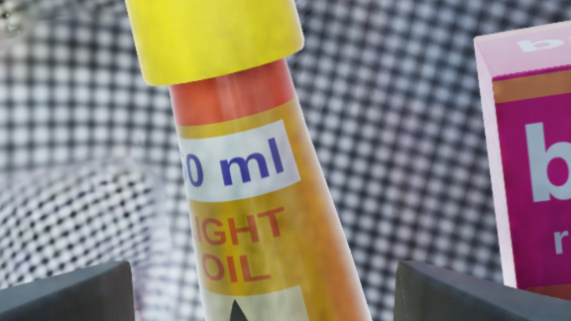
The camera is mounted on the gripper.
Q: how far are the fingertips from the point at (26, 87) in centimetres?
Looks like 7.7 cm.
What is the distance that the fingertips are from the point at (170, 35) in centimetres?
I estimate 3.9 cm.
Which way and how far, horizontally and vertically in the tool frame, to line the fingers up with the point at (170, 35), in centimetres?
You'd move 1.2 cm left and 3.6 cm up.
